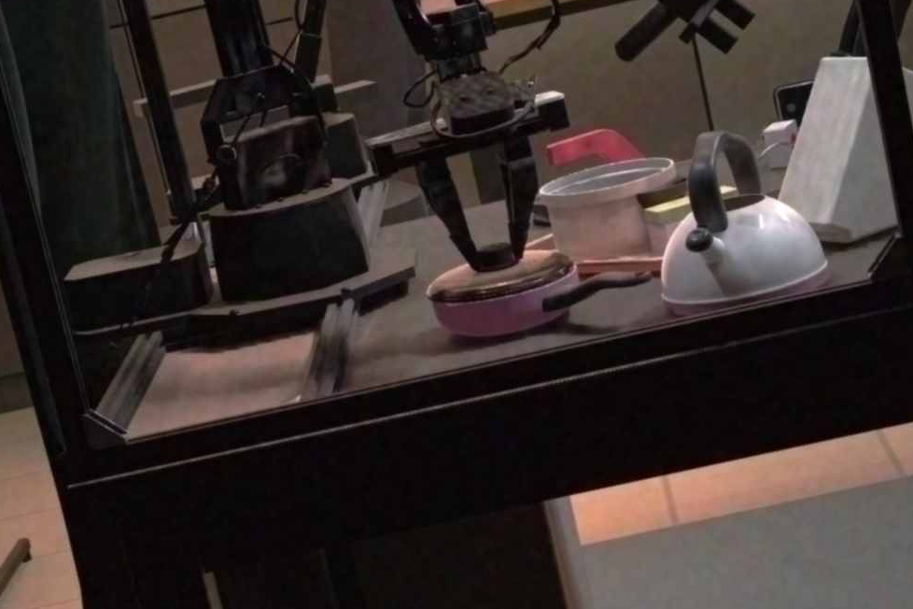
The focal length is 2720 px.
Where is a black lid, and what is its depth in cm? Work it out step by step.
Location: (550, 267)
Edges: (430, 284), (568, 256)
Size in the image = √((568 − 430)² + (284 − 256)²) = 141 px
Real size ≈ 10.7 cm
Distance from the camera = focal length × real size / size in the image = 2720 × 10.7 / 141 = 206.4 cm
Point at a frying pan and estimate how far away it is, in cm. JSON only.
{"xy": [476, 317], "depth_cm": 202.5}
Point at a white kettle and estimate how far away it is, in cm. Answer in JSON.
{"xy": [702, 274], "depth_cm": 194.6}
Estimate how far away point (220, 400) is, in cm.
205.9
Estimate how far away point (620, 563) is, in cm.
394.2
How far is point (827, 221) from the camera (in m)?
2.06
